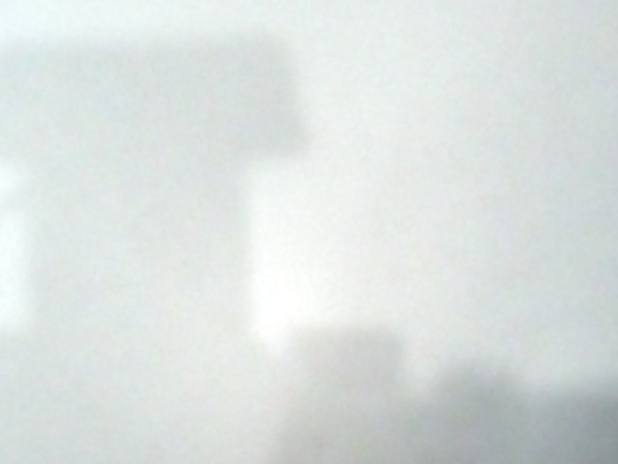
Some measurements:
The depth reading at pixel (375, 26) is 17.3 cm.
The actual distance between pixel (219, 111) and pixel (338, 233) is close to 4.3 cm.
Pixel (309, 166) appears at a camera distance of 17.1 cm.
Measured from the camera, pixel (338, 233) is 17.2 cm away.
